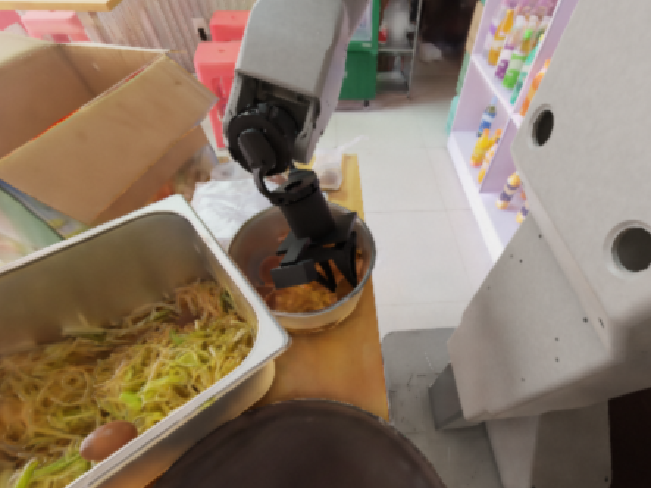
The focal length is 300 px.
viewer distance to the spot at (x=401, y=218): 161 centimeters.
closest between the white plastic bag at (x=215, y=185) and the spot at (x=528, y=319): The spot at (x=528, y=319).
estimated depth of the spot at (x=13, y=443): 36 centimeters.
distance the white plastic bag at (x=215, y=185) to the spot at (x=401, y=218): 119 centimeters.
